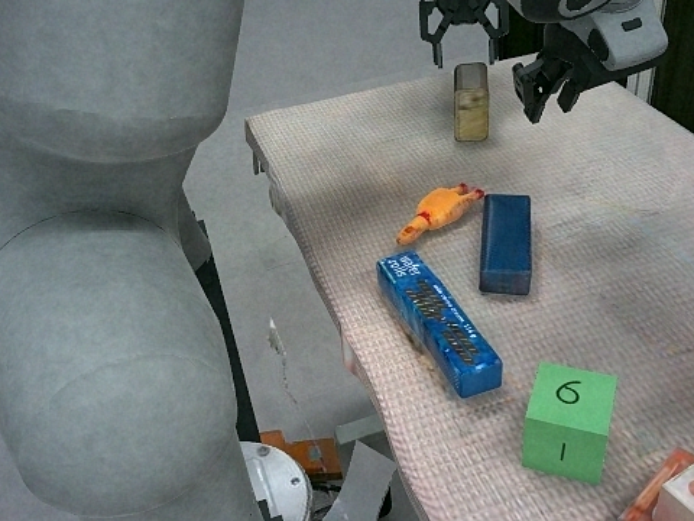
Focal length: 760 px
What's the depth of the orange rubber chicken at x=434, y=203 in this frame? Approximately 97.1 cm
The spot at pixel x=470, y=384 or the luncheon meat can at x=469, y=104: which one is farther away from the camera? The luncheon meat can at x=469, y=104
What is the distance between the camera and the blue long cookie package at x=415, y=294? Approximately 83.5 cm
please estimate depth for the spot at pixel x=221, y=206 Approximately 241.5 cm
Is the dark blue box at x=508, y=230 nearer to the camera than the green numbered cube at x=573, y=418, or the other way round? The green numbered cube
